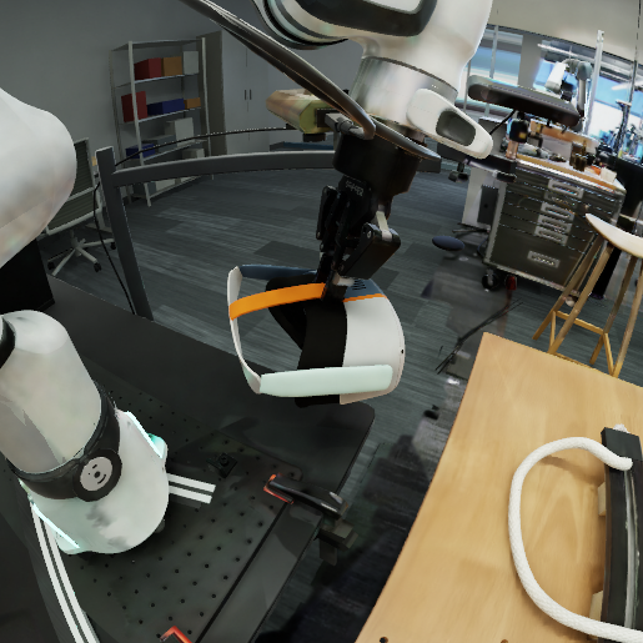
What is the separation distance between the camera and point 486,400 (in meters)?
0.52

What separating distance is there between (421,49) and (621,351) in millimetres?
1492

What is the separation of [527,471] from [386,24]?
505 millimetres

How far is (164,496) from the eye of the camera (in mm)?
339

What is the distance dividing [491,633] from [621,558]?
17.0 cm

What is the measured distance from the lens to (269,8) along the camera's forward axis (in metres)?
0.23

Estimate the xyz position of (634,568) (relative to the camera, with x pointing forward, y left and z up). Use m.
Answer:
(0.231, -0.348, -0.278)

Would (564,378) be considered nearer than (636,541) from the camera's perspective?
No

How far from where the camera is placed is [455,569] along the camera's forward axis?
1.056 feet

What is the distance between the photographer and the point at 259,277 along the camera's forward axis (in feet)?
1.49

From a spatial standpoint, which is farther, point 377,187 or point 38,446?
point 377,187

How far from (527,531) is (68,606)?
557 mm

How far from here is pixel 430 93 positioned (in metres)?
0.23

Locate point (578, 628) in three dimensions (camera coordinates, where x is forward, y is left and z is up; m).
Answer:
(0.200, -0.246, -0.301)

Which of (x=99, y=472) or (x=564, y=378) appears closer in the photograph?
(x=99, y=472)

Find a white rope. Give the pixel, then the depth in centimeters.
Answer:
[516, 486], 38.2 centimeters

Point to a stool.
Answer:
[624, 239]

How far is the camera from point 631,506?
0.30 metres

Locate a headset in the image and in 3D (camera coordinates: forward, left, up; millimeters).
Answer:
[370,335], at (341, -46, -13)

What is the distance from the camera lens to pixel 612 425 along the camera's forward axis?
1.499 feet
